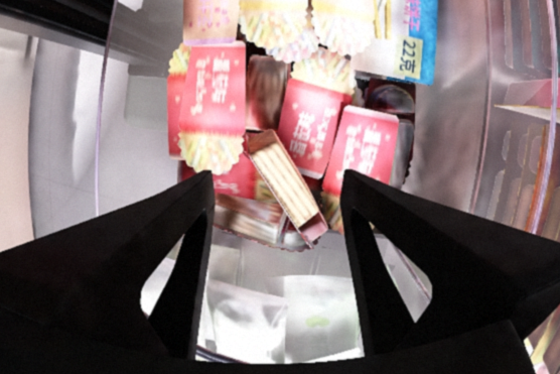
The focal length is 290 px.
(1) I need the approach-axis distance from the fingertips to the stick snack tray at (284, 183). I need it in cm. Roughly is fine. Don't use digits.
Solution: nine centimetres
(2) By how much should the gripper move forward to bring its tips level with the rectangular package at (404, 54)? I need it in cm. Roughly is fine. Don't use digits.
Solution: fifteen centimetres
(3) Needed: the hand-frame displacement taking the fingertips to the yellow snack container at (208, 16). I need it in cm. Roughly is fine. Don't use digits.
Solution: five centimetres left, five centimetres up, seventeen centimetres forward
